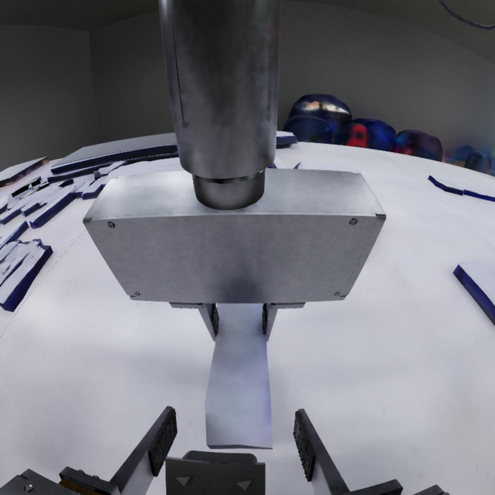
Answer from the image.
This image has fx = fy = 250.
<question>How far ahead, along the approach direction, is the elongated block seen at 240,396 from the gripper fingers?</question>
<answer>5.0cm</answer>
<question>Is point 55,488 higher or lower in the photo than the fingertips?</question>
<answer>lower</answer>
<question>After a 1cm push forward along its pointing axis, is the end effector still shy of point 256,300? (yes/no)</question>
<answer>yes</answer>
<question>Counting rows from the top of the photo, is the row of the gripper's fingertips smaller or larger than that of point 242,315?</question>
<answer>larger</answer>
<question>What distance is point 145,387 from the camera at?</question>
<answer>27.8cm</answer>
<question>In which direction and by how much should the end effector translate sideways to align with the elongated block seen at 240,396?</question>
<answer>right by 0.3cm</answer>
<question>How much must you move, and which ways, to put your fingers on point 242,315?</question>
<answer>right by 0.3cm, then up by 6.0cm, then forward by 12.1cm</answer>
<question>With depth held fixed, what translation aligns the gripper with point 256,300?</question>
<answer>right by 1.5cm, then up by 8.8cm</answer>
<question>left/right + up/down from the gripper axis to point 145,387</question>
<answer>left by 12.4cm, then down by 4.7cm</answer>
